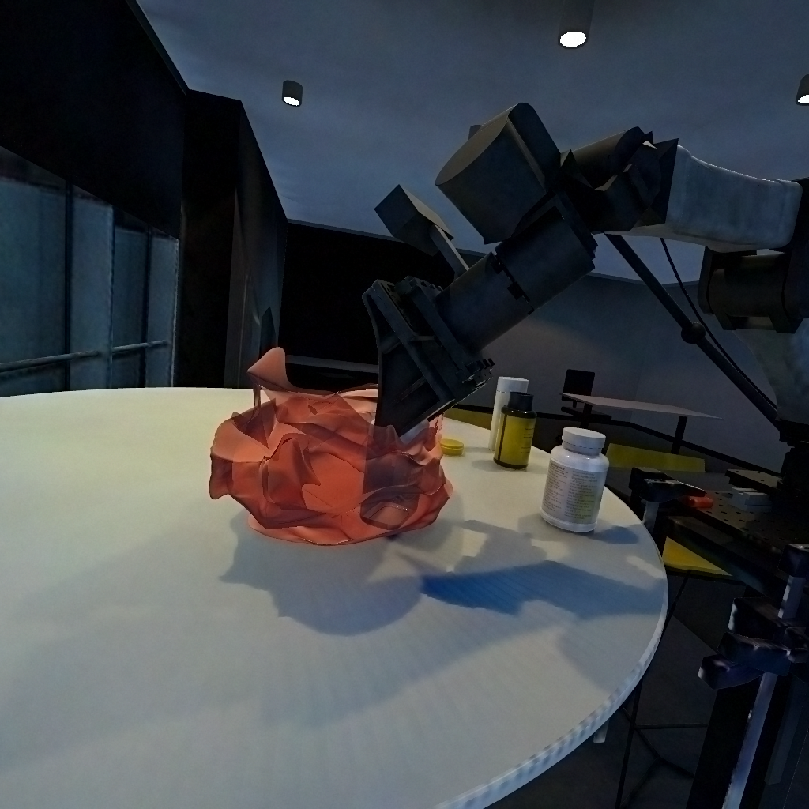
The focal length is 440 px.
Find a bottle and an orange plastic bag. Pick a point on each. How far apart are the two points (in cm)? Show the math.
Bottle: at (506, 450), depth ≈ 61.3 cm
Orange plastic bag: at (302, 453), depth ≈ 28.3 cm
Gap across the image ≈ 21.0 cm
Depth gap = 61.3 - 28.3 = 33.0 cm
Straight-line distance = √(gap across the image² + depth gap²) = √(21.0² + 33.0²) = 39.1 cm
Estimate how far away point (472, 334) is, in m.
0.330
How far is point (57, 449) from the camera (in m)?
0.488
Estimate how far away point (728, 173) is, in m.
0.358
